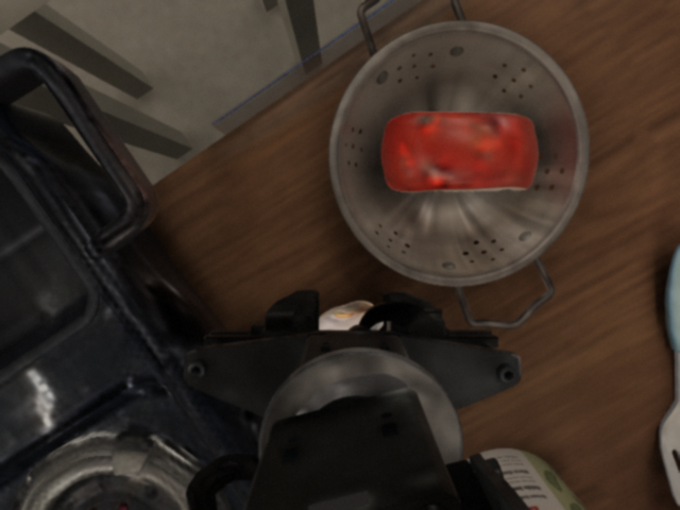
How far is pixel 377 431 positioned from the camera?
0.073 m

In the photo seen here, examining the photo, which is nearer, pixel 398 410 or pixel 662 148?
pixel 398 410

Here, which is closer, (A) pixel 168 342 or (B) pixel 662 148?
(A) pixel 168 342

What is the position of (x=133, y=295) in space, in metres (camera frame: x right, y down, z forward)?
(-0.076, 0.015, 0.167)

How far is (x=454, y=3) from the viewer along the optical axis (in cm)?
16.4

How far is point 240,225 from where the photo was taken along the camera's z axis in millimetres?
207

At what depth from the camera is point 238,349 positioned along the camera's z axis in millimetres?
134

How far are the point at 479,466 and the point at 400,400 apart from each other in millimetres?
17

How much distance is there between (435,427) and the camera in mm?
90

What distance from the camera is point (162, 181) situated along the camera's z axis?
0.206 meters

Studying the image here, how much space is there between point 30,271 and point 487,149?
0.648 ft

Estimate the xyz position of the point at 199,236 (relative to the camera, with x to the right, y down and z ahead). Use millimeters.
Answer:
(-65, -9, 208)

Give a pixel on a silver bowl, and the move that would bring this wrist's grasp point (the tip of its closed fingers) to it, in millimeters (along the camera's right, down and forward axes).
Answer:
[477, 58], offset (49, -103, -24)

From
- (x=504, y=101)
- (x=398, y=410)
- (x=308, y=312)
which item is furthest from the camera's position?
(x=504, y=101)

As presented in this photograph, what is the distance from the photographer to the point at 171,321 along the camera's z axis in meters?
0.171

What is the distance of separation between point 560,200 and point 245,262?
0.135 metres

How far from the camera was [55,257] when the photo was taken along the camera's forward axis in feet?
0.651

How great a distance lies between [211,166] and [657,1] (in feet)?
0.684
